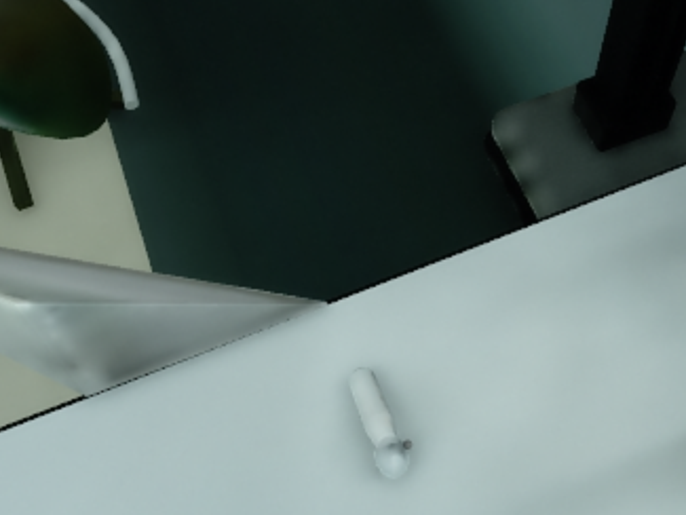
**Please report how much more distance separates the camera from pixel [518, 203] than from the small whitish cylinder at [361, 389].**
87 centimetres.

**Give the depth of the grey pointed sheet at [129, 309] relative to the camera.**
93 centimetres.

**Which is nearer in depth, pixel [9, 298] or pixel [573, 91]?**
Pixel [9, 298].

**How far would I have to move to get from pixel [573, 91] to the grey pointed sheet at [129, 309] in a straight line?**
118 centimetres.

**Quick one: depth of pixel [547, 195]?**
168 centimetres.

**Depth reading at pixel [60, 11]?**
173 centimetres.

